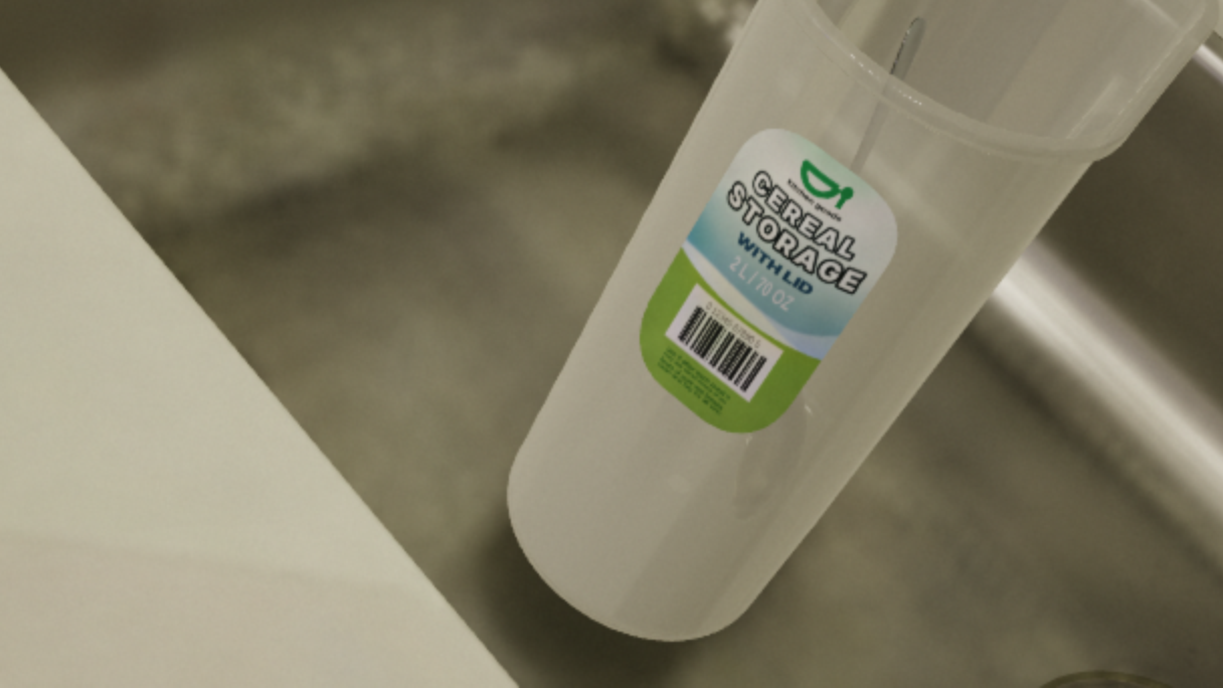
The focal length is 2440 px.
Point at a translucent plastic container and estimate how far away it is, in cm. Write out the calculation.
Pixel: (733, 395)
Endpoints: (692, 124), (957, 338)
Size in pixels = √((957 - 692)² + (338 - 124)²) = 341 px
True size ≈ 8.6 cm
Distance from the camera = focal length × true size / size in pixels = 2440 × 8.6 / 341 = 61.5 cm
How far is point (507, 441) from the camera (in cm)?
74.2
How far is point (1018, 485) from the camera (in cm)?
81.2
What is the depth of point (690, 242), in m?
0.616
